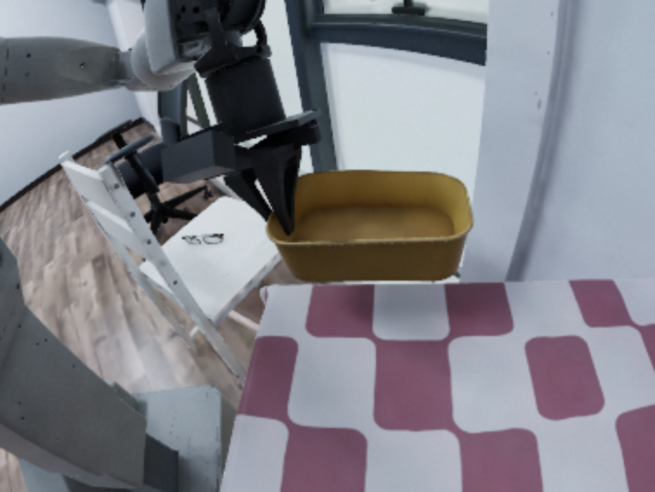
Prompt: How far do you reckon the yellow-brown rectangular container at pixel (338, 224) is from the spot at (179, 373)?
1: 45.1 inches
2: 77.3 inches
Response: 1

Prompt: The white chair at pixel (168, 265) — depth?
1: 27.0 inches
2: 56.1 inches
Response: 1

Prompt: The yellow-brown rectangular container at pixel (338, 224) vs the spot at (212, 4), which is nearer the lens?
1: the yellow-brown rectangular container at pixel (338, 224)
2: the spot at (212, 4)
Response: 2

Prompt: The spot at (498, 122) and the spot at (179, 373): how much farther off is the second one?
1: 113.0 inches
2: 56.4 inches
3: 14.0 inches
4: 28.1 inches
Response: 4

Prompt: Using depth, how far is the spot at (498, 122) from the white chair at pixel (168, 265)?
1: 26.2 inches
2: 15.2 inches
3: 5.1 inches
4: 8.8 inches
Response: 1

